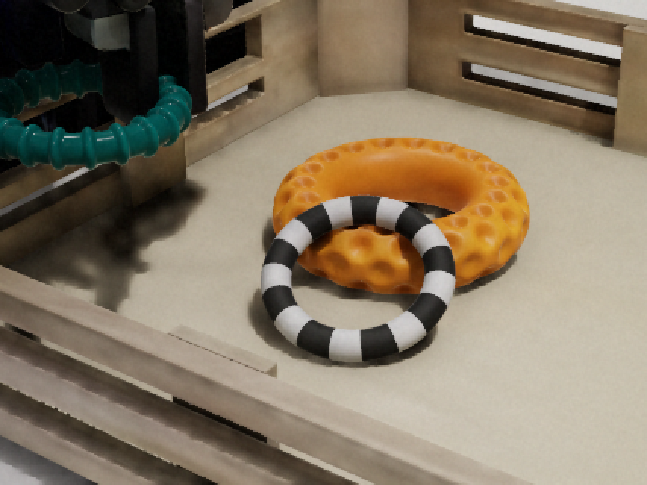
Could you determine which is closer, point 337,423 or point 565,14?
point 337,423

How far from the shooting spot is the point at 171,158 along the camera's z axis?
0.511 m

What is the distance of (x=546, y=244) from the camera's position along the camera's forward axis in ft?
1.547

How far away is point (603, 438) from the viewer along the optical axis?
37.5 centimetres

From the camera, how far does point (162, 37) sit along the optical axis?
41.4cm

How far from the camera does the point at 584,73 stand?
539 mm

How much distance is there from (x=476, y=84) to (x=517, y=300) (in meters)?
0.158

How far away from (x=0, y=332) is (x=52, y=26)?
0.296 metres

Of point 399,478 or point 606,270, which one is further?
point 606,270

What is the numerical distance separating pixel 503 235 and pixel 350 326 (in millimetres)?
60

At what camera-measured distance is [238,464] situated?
1.055 feet

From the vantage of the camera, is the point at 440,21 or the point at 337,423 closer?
the point at 337,423

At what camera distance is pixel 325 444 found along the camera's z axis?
0.985 ft

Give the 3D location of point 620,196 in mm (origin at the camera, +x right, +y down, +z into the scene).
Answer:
(110, -17, 503)

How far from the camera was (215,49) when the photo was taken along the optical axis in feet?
2.389

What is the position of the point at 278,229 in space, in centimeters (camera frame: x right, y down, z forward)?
(-1.5, -0.4, 46.2)

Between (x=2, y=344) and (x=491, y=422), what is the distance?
136 mm
